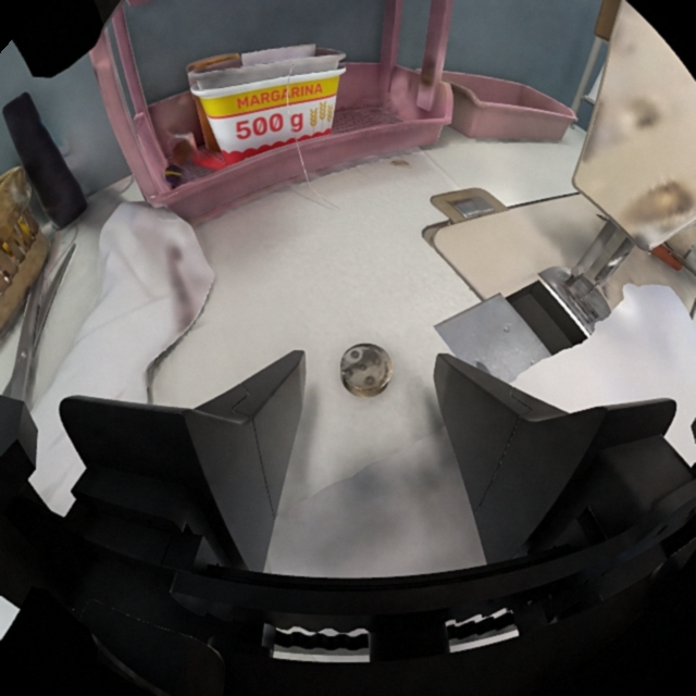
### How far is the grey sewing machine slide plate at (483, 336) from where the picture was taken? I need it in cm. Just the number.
14.8

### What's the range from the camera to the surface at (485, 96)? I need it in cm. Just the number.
32.8

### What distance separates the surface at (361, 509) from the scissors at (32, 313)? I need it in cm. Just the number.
24.7

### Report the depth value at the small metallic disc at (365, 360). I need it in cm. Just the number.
13.0

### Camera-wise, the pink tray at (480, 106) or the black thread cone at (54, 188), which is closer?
black thread cone

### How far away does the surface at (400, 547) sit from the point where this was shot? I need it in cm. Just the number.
9.9

